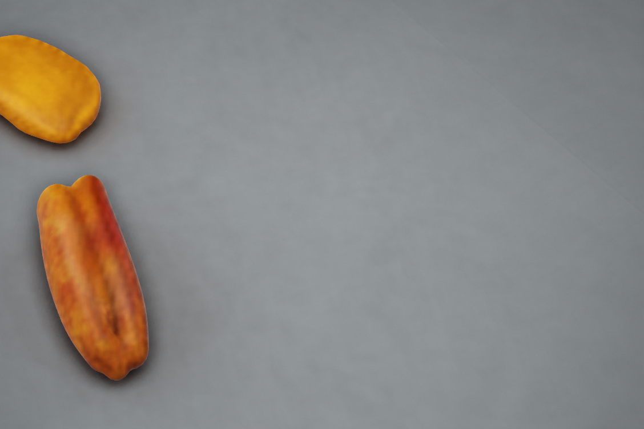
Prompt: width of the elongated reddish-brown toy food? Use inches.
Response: Around 0.9 inches

